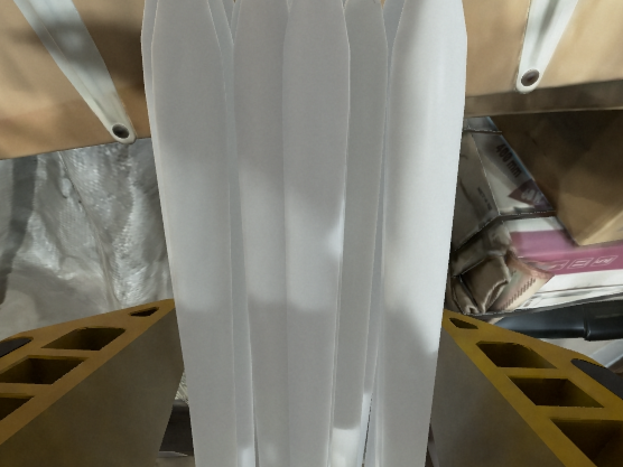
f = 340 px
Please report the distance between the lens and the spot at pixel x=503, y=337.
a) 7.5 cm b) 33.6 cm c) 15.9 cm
a)
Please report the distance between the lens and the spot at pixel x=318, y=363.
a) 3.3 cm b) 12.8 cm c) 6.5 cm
c)
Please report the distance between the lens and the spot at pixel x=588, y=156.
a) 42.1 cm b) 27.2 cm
a)
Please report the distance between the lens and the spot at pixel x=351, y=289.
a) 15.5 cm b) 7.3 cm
b)
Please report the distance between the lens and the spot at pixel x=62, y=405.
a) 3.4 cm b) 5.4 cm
b)
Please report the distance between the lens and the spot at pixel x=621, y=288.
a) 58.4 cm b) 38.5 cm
a)
